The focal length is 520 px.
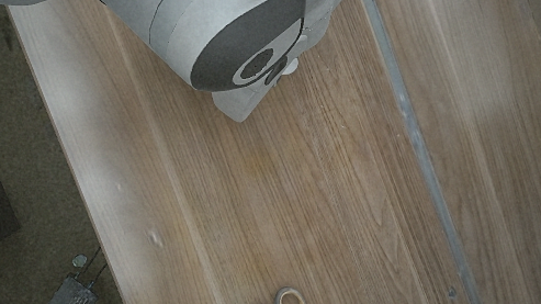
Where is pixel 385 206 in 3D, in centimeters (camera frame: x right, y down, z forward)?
(16.6, 7.9, 75.5)

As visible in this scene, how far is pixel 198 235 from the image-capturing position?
26.42 inches

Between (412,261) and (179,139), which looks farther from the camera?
(412,261)

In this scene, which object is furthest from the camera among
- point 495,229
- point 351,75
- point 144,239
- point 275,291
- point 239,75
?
point 495,229

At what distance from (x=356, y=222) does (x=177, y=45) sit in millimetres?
451

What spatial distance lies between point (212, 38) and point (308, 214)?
40.7 cm

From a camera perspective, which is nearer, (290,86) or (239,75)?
(239,75)

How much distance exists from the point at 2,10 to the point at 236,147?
1.06 metres

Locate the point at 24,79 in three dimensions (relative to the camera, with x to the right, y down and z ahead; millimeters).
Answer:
(-679, -200, 1412)

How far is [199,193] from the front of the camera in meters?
0.67

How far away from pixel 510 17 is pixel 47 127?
1167 millimetres

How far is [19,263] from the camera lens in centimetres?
138.9

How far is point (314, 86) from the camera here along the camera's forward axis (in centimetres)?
72.8

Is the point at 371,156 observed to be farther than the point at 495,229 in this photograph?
No

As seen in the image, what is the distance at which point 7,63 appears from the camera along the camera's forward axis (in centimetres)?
140.0

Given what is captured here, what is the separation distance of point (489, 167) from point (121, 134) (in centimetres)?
55.1

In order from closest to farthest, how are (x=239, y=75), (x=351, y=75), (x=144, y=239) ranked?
(x=239, y=75), (x=144, y=239), (x=351, y=75)

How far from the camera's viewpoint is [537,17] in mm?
1049

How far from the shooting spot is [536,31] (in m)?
0.85

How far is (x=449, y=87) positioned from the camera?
794 mm

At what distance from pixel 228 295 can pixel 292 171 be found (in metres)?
0.19

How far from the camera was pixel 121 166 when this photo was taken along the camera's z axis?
25.40 inches

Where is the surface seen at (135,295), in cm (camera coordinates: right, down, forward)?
(-17.1, 18.2, 64.4)
